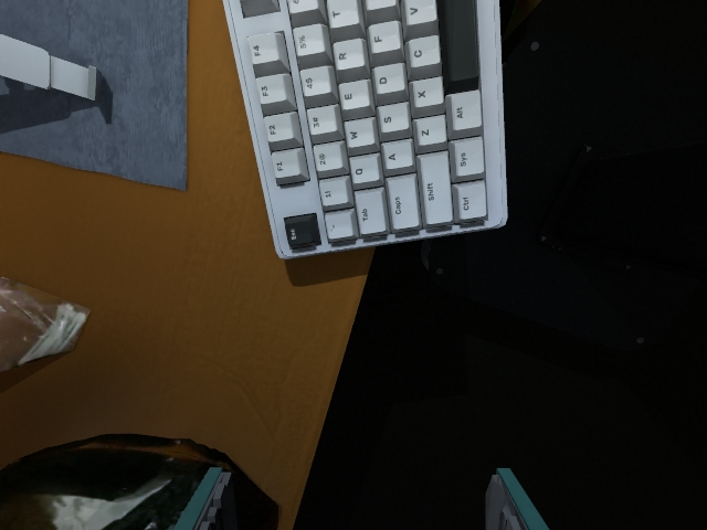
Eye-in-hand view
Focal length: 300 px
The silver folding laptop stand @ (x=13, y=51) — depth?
About 17.5 centimetres.
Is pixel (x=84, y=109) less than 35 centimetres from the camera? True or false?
True.
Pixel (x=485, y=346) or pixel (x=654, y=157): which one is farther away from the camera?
Pixel (x=485, y=346).
